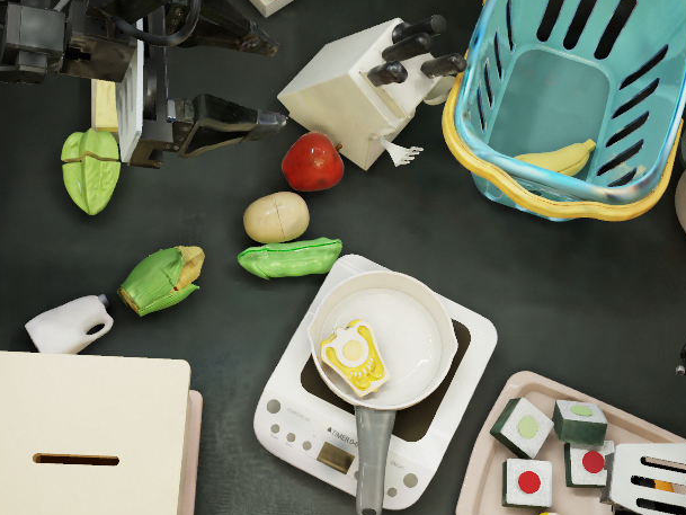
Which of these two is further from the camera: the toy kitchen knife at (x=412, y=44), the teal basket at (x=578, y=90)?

The teal basket.

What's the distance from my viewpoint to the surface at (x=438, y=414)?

Somewhere near 80.7 cm.

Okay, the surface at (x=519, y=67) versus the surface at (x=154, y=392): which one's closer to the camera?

The surface at (x=154, y=392) is closer to the camera.

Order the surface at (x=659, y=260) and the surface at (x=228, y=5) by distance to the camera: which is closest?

Looks like the surface at (x=228, y=5).

